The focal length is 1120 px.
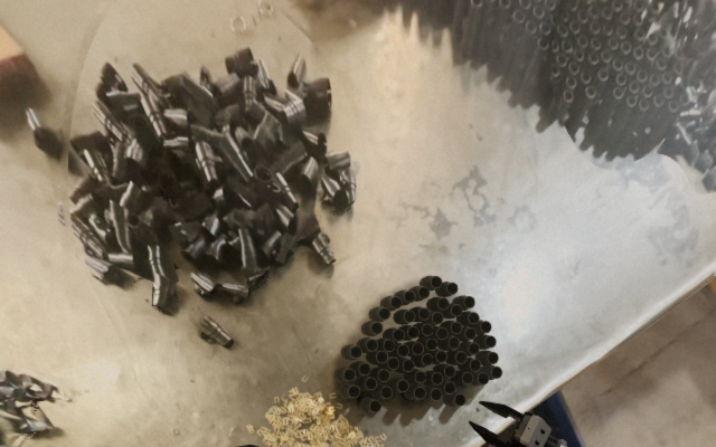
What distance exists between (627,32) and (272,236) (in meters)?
0.768

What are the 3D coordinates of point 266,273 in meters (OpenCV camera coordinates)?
(-0.148, 0.081, 1.816)

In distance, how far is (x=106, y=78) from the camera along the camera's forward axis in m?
1.756

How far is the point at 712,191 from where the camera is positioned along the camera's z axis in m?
2.062

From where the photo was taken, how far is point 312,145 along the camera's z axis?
1.845 metres

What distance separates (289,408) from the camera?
1795 millimetres

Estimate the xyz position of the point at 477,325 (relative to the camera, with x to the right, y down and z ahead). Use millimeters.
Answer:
(201, 173, 1880)

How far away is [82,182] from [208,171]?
0.648 ft

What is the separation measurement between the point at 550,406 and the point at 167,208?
45.35 inches

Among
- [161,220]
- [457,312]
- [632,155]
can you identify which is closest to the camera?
[161,220]

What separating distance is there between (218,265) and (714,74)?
1003 mm

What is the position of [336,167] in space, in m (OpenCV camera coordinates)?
(-0.036, -0.094, 1.855)

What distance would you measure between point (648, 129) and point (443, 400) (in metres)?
0.627

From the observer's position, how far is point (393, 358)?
182.3cm

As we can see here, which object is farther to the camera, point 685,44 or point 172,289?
point 685,44

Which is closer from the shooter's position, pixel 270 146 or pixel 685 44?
pixel 270 146

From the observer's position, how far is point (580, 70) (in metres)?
2.001

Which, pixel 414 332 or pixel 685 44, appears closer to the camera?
pixel 414 332

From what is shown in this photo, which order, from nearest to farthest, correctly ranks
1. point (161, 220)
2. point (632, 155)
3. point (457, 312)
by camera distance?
point (161, 220) → point (457, 312) → point (632, 155)

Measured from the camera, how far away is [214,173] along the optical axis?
1.787 meters

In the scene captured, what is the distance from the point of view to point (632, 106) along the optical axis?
2025 millimetres

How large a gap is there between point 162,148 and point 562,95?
0.716 m

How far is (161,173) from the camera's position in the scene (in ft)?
5.777
